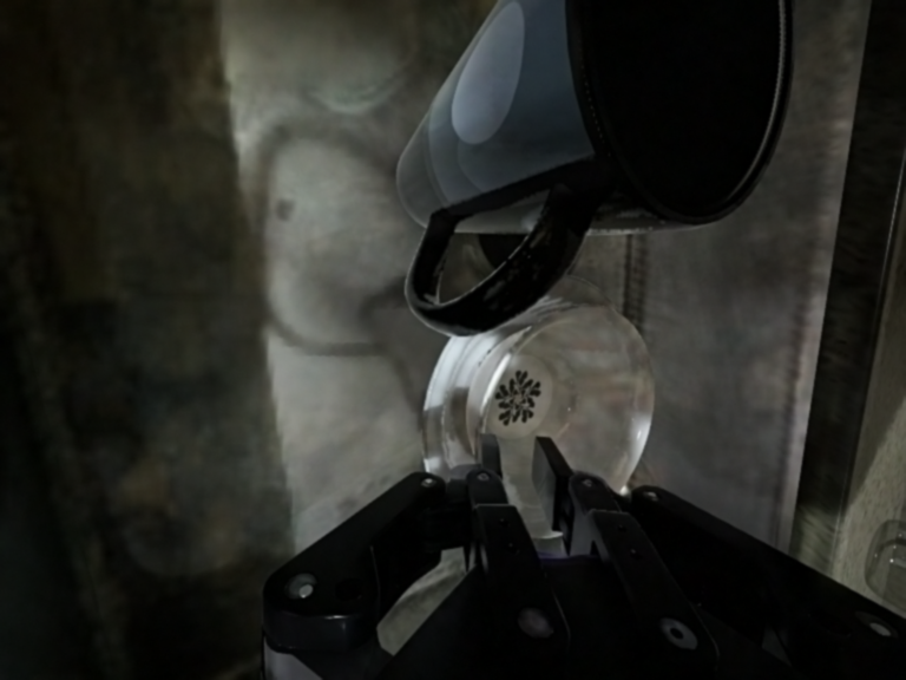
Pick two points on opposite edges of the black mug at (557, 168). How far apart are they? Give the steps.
Actual size ≈ 14.7 cm
Edge pixels: (397, 168), (766, 168)
Apparent size = 766 − 397 = 369 px
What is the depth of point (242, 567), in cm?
20.8
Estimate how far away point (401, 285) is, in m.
0.229
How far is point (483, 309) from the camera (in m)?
0.100
